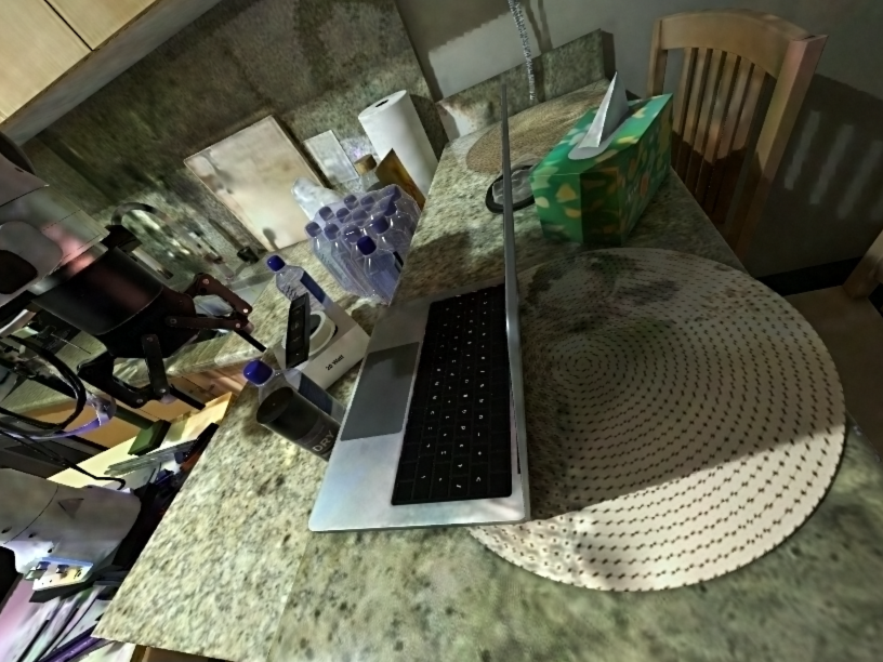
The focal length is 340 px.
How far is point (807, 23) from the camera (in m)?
0.796
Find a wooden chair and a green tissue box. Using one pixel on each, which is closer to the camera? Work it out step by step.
Wooden chair: pixel (762, 41), depth ≈ 51.7 cm
Green tissue box: pixel (627, 144), depth ≈ 40.2 cm
Compare the depths: 40.2 < 51.7
Answer: green tissue box
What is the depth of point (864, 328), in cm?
56.0
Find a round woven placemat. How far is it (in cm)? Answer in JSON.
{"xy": [658, 425], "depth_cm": 28.2}
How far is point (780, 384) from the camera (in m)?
0.268
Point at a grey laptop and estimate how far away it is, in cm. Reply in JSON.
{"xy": [423, 375], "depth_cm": 40.2}
